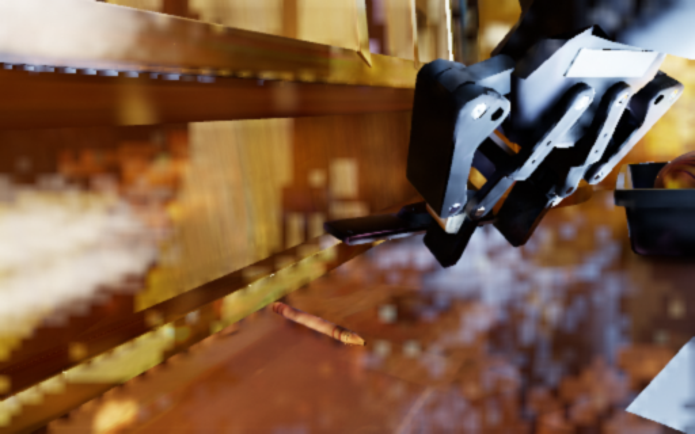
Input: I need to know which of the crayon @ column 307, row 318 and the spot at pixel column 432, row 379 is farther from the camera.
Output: crayon @ column 307, row 318
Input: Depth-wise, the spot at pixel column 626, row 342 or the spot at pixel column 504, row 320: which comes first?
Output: spot at pixel column 626, row 342
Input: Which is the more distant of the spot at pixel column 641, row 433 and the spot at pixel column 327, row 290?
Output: spot at pixel column 327, row 290
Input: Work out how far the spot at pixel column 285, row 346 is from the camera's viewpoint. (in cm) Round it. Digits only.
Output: 26
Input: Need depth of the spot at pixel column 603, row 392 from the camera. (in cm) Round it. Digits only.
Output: 18
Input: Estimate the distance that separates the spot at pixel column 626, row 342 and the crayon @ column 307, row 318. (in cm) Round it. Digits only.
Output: 17
